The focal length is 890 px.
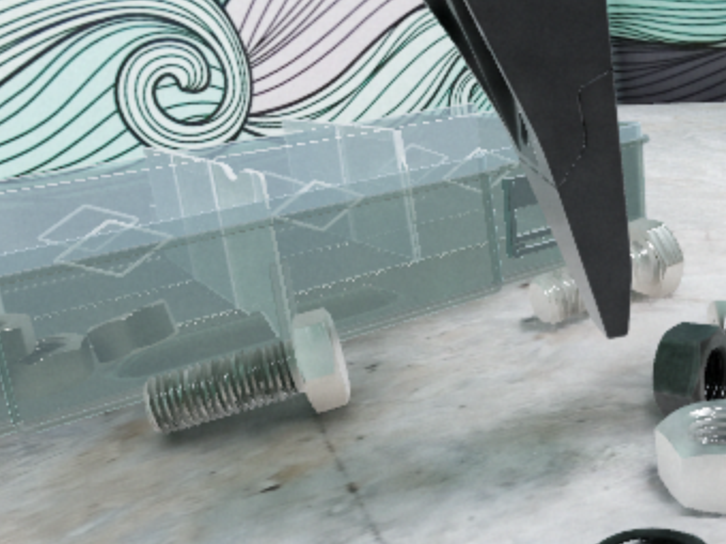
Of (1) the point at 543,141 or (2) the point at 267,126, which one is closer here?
(1) the point at 543,141

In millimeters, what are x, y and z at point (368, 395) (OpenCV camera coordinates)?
(2, 33, 249)

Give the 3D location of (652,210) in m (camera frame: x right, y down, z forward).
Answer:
(0.137, -0.029, 0.407)

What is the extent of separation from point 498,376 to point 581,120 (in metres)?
0.129

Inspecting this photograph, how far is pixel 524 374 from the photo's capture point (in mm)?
242

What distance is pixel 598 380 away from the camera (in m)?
0.228

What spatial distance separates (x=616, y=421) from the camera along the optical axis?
0.204 meters

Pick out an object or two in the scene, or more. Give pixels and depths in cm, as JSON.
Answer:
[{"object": "screw", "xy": [327, 387], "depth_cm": 23.6}]

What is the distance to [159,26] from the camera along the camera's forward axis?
728 millimetres

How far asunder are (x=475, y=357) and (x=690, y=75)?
2.464 feet

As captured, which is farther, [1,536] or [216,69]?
[216,69]

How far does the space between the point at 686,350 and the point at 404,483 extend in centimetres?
6.8

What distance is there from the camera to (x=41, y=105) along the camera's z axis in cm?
68.6

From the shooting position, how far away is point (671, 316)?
10.40 inches

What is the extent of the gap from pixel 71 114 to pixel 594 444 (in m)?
0.587

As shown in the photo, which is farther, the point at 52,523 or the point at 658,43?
the point at 658,43

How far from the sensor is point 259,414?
25.0 cm

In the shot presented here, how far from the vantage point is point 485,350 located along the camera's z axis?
0.870 feet
